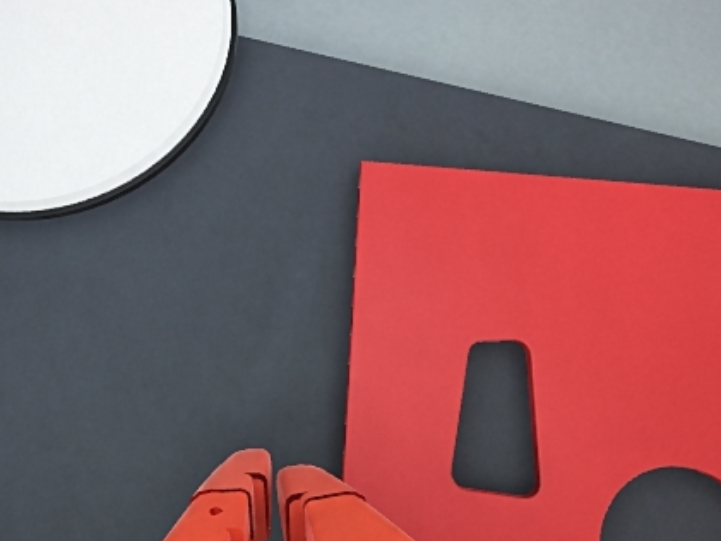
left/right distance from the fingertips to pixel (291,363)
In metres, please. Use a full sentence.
The horizontal offset in the image from the tool tip to pixel (291,363) is 0.010m left.

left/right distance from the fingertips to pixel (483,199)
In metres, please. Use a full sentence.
The horizontal offset in the image from the tool tip to pixel (483,199) is 0.038m right.

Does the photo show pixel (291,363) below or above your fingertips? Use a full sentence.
In the photo, pixel (291,363) is above the fingertips.

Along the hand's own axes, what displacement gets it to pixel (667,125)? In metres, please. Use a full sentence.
Using the gripper's own axes, the move from the fingertips to pixel (667,125) is 0.093m right, 0.043m up and 0.081m forward.

